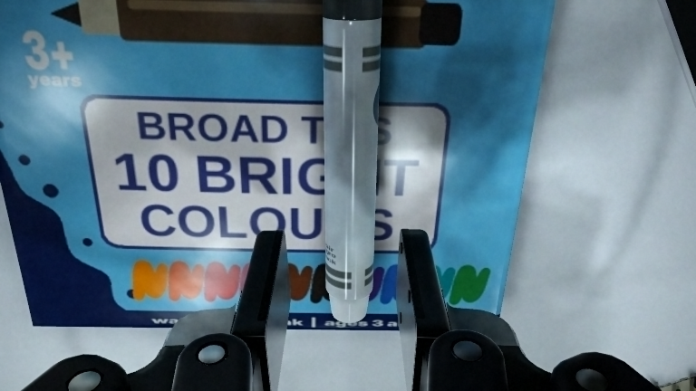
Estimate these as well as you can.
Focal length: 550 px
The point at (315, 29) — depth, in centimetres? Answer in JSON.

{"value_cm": 14.7}

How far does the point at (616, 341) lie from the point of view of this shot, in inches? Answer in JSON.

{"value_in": 8.6}

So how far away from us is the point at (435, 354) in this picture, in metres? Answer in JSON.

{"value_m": 0.089}

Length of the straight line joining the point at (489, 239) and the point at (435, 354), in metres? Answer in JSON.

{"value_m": 0.094}

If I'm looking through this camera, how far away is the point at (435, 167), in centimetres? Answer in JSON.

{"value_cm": 16.5}

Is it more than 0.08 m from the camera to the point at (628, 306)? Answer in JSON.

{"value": true}

